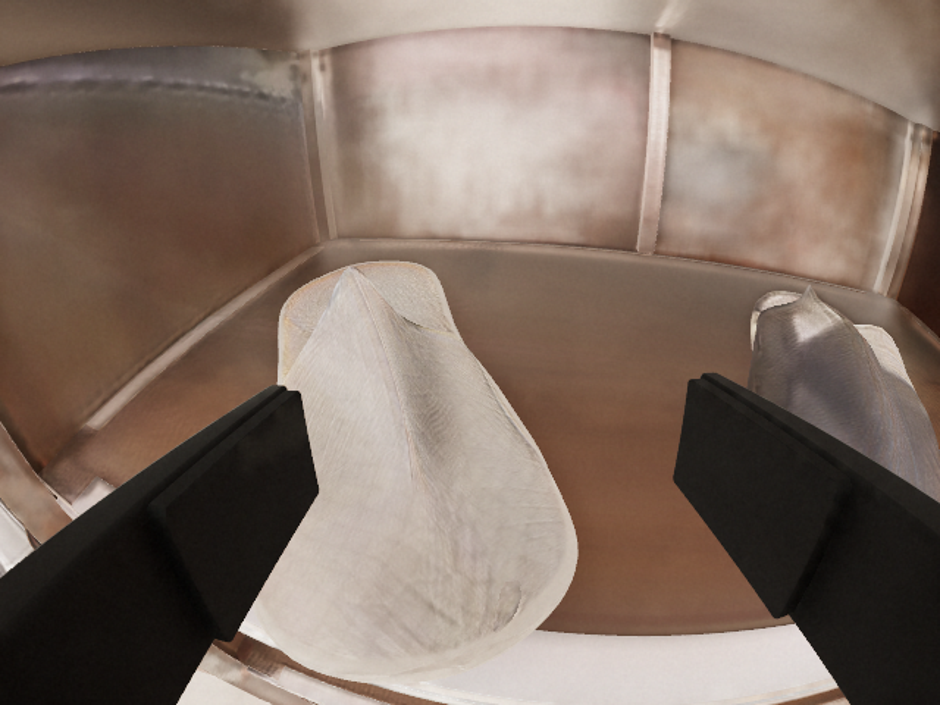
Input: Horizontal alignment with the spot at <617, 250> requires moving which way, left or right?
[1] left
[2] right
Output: [2]
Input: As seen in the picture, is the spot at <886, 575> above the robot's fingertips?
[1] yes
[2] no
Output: [2]
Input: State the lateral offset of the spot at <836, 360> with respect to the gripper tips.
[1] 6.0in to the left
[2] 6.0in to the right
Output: [2]
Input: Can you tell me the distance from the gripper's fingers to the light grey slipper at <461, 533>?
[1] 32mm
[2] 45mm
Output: [2]
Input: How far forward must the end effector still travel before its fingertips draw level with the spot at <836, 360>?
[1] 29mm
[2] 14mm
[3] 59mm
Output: [3]
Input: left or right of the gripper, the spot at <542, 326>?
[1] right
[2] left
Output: [1]
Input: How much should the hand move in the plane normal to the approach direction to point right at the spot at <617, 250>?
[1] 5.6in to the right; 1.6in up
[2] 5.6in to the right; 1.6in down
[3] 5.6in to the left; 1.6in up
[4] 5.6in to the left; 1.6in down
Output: [1]
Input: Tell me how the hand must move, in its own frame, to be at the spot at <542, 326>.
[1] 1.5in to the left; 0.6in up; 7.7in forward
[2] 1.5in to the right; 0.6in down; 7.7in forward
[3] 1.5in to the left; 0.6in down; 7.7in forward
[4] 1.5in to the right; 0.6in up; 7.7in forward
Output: [2]
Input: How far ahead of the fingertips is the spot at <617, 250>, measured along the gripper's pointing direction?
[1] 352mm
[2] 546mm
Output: [1]
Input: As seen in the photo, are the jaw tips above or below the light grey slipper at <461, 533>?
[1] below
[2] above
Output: [2]
